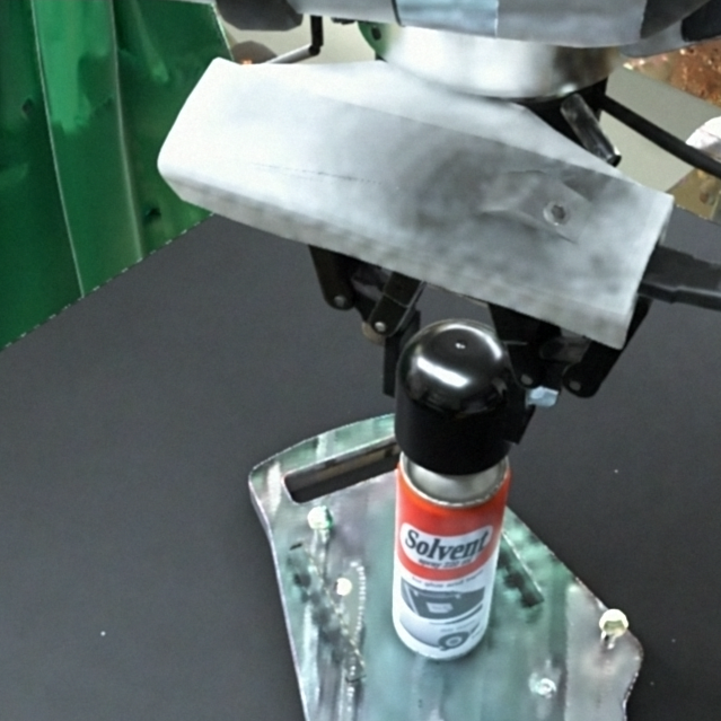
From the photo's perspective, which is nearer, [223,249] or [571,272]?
[571,272]

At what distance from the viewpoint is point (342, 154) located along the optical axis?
0.28m

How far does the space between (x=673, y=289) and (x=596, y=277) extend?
2.1 cm

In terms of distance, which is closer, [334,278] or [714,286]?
[714,286]

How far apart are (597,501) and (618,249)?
1.464 ft

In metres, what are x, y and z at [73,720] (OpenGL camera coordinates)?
(-0.153, -0.193, -0.581)

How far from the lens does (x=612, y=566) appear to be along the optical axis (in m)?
0.64

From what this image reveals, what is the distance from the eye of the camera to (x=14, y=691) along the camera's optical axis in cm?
59.3

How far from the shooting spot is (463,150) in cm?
27.3

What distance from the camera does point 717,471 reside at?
690 mm

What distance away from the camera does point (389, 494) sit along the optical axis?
2.149 ft

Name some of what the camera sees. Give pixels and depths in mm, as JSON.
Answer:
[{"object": "mounting plate", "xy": [545, 668], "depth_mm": 573}, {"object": "black cap", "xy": [442, 421], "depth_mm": 422}]

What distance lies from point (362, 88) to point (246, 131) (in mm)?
35

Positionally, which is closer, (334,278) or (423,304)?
(334,278)

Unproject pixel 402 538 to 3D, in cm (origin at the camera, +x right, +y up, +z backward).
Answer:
(2.1, -8.7, -51.8)

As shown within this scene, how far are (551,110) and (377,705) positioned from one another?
361 mm

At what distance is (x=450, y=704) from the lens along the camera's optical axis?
56.0cm

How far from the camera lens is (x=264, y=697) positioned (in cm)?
58.7
